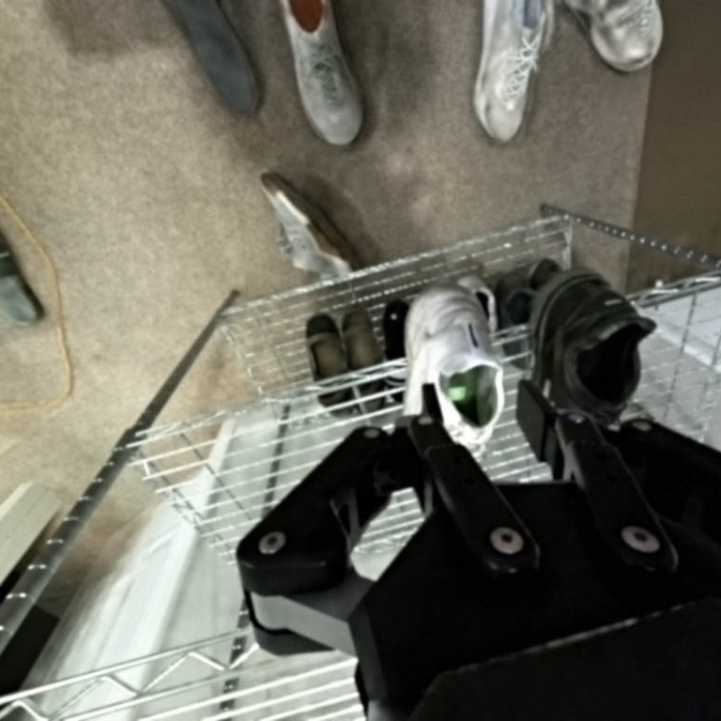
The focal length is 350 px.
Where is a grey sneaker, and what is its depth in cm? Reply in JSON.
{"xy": [298, 232], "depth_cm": 80.9}
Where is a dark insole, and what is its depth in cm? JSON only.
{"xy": [240, 93], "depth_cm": 73.8}
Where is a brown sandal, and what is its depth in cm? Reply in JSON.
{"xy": [357, 340], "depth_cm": 89.5}
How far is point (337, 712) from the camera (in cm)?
29.0
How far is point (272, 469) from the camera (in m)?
0.89
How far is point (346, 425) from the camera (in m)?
1.03
